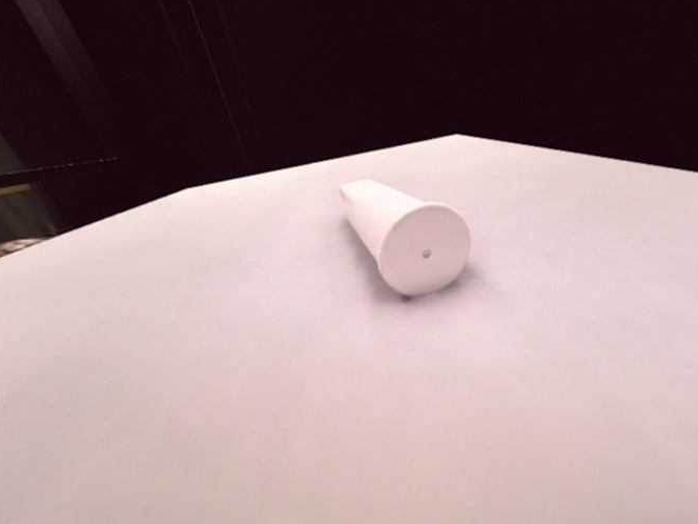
### From where the camera is, is the surface at (569,495) the more distant one compared to the white tapered container at (417,241)? (Y/N)
N

### Camera-to-surface at (212,452) range? A rough figure will do.
5 cm

### Tell me the distance between the surface at (164,508) and the white tapered container at (417,241). A rough figure will do.
7 cm

### How far into the scene is the surface at (129,402), counting from the camera? A rough figure will do.
6 cm

### If you stretched a string from the surface at (279,133) straight to the surface at (526,516), how long would it be? A rough figure will do.
118 cm

### Depth estimate for the surface at (159,386), please. A rough figure will do.
6 cm

